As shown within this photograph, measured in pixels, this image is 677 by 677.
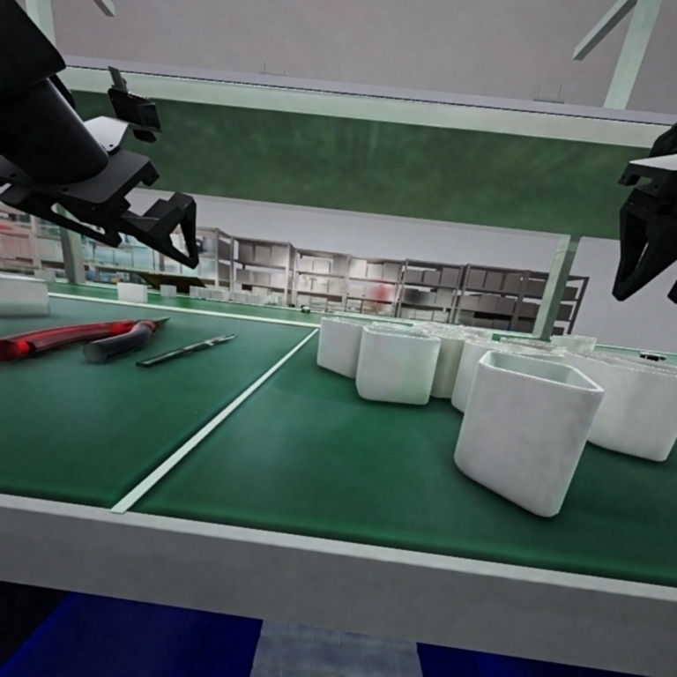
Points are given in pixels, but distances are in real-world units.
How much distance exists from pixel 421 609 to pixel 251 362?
0.156 metres

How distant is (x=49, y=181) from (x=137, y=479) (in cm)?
24.4

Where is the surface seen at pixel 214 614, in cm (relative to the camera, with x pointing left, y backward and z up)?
(22.3, -35.7, -49.7)

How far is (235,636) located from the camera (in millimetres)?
337

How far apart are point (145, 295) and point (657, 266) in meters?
0.781

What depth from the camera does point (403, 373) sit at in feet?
0.387

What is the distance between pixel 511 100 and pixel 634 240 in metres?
0.394

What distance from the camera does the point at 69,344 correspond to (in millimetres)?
159

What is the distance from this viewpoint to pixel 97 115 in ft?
1.422

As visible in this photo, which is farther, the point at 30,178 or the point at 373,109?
the point at 373,109

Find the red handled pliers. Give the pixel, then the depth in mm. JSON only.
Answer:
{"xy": [47, 339], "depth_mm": 134}

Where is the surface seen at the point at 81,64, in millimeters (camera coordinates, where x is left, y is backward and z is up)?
(482, -372, 514)

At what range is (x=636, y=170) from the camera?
0.483ft

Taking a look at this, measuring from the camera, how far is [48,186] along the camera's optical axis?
0.497 feet

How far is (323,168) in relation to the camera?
524mm

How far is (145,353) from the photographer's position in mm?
157

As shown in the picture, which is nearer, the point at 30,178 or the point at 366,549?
the point at 366,549

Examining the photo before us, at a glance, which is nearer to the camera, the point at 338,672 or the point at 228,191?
the point at 338,672
